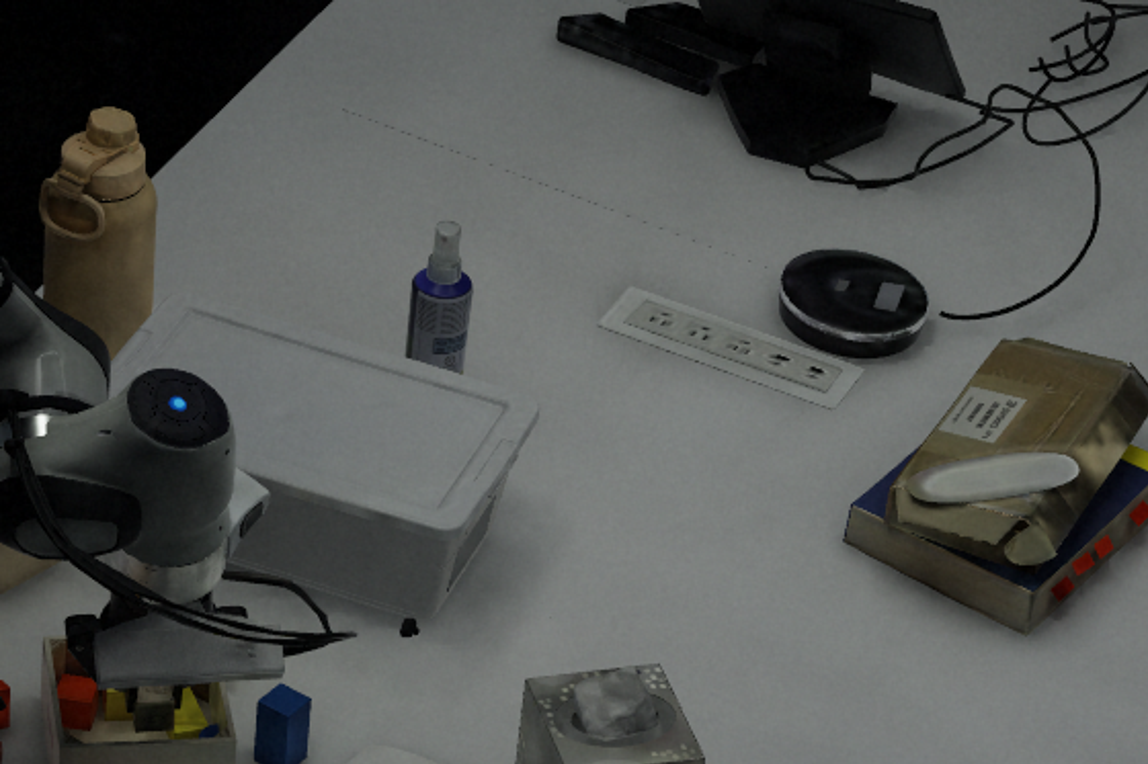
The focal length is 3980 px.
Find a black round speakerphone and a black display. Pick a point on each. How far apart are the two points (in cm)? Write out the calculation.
Black round speakerphone: pixel (829, 318), depth ≈ 357.4 cm
Black display: pixel (800, 35), depth ≈ 378.6 cm
Difference in the image plane ≈ 29.5 cm
Depth difference = 378.6 − 357.4 = 21.2 cm
Straight-line distance = √(difference in the image plane² + depth difference²) = √(29.5² + 21.2²) = 36.3 cm
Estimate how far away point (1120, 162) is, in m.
3.897
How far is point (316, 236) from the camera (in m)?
3.612
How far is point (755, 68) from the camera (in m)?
3.898
